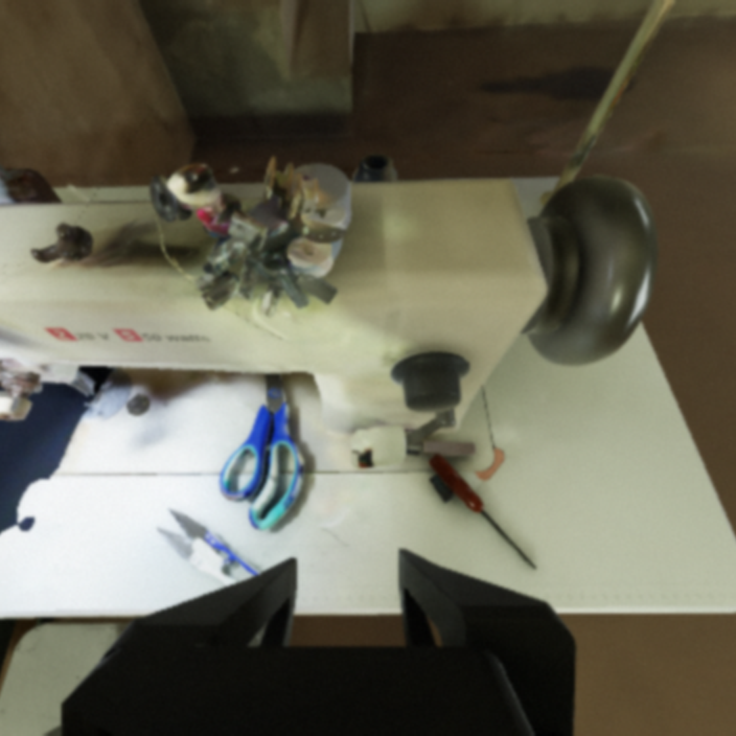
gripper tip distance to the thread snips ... 248 millimeters
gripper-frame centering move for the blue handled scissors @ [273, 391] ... left 85 millimeters, up 41 millimeters
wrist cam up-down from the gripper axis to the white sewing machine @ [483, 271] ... up 125 millimeters
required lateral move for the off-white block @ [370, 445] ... right
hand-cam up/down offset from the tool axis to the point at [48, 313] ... up 105 millimeters
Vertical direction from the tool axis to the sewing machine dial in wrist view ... up
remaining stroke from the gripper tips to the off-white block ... 157 millimeters
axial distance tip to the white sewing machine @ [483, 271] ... 51 millimeters
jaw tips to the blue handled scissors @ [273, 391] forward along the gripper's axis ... 251 millimeters
